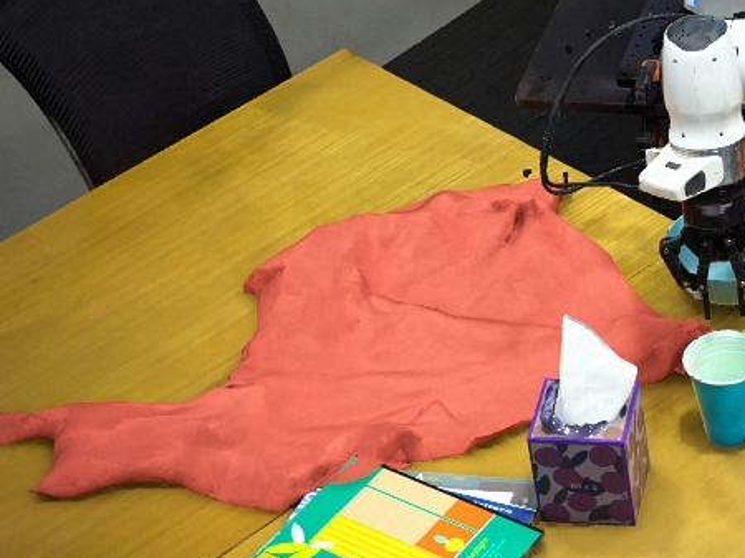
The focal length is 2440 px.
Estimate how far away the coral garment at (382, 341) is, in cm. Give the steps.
Real span ≈ 74.5 cm
Edge pixels: (54, 444), (618, 268)
Apparent span = √((618 − 54)² + (444 − 268)²) = 591 px
Depth = focal length × real span / apparent span = 2440 × 74.5 / 591 = 307.6 cm
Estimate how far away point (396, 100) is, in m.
3.566
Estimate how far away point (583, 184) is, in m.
2.841
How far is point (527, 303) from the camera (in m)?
3.134
